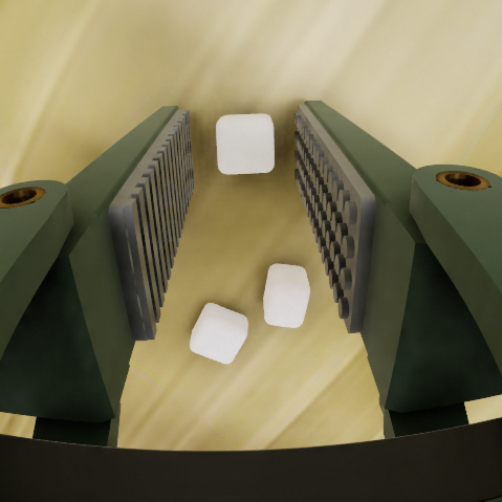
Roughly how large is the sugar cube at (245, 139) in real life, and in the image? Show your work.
Physical size ≈ 1.7 cm
Endpoints: (245, 114), (245, 173)
Apparent size = 173 - 114 = 59 px
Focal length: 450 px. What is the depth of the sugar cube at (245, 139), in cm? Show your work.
Depth = focal length * physical size / apparent size = 450 * 1.7 / 59 = 13.0 cm
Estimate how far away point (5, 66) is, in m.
0.127
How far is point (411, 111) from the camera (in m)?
0.133
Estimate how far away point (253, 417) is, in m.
0.173
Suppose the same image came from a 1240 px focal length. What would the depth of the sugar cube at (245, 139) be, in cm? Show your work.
Depth = focal length * physical size / apparent size = 1240 * 1.7 / 59 = 35.7 cm
